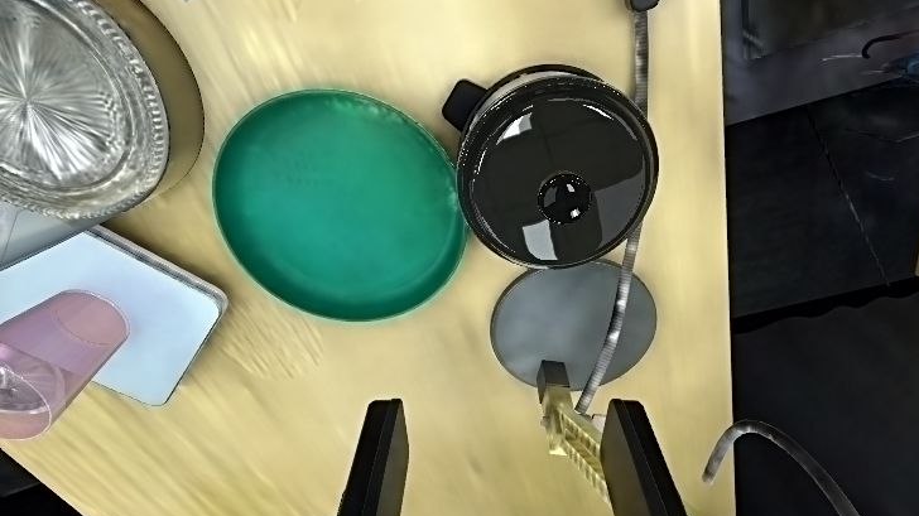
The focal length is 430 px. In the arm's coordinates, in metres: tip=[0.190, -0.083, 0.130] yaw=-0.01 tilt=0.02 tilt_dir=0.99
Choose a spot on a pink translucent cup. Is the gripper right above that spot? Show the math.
Pink translucent cup: at (80, 342)
Where the gripper would land: (489, 189)
Gap right in the image ≈ -0.290 m
Gap up in the image ≈ -0.116 m
Image right, in the arm's axes = (cos(yaw), sin(yaw)) = (cos(-0.01), sin(-0.01)) = (1.000, -0.010)
Image up, in the arm's axes = (-sin(yaw), cos(yaw)) = (0.010, 1.000)
Move = gap right × image right + gap up × image up = -0.290 × (1.000, -0.010) + (-0.116) × (0.010, 1.000) = (-0.291, -0.113) m
Goal = tip + move = (0.190, -0.083) + (-0.291, -0.113) = (-0.101, -0.196) m
Length of the move = √((-0.291)² + (-0.113)²) = 0.312 m
Lined up (within 0.02 m)? 0.312 ≥ 0.02, so no
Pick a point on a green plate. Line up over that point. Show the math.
Green plate: at (385, 192)
Where the gripper would land: (489, 189)
Gap right in the image ≈ -0.077 m
Gap up in the image ≈ -0.029 m
Image right, in the arm's axes = (cos(yaw), sin(yaw)) = (cos(-0.01), sin(-0.01)) = (1.000, -0.010)
Image up, in the arm's axes = (-sin(yaw), cos(yaw)) = (0.010, 1.000)
Move = gap right × image right + gap up × image up = -0.077 × (1.000, -0.010) + (-0.029) × (0.010, 1.000) = (-0.077, -0.028) m
Goal = tip + move = (0.190, -0.083) + (-0.077, -0.028) = (0.113, -0.111) m
Length of the move = √((-0.077)² + (-0.028)²) = 0.082 m
Lined up before the move (within 0.02 m)? 0.082 ≥ 0.02, so no
